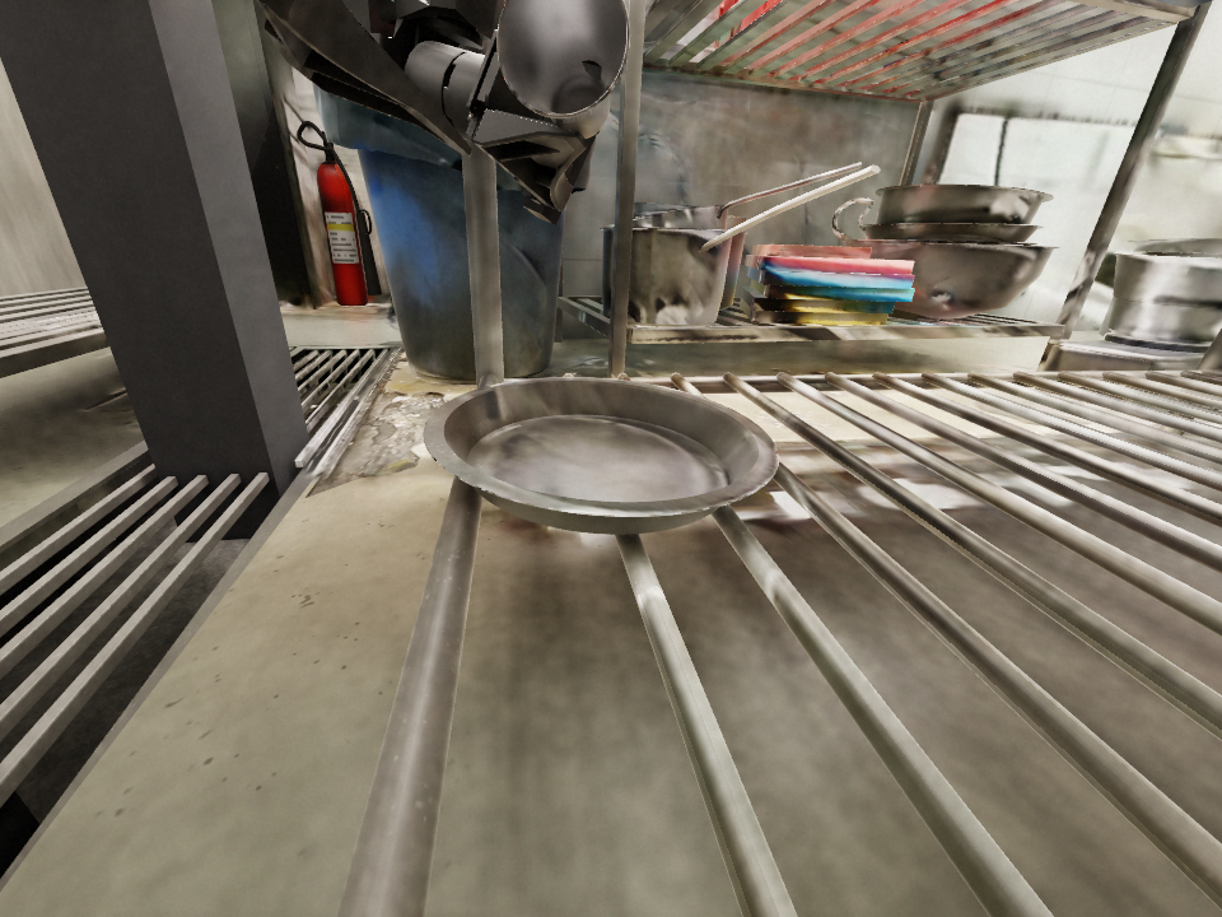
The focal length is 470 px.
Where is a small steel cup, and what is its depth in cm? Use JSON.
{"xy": [544, 45], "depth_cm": 25.1}
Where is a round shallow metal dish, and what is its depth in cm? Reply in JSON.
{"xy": [530, 464], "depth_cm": 37.8}
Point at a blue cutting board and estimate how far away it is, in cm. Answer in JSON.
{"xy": [878, 280], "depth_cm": 97.3}
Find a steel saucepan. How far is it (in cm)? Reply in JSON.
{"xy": [690, 217], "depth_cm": 85.9}
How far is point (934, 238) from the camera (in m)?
1.061
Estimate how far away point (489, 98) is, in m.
0.305
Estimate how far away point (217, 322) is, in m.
0.571
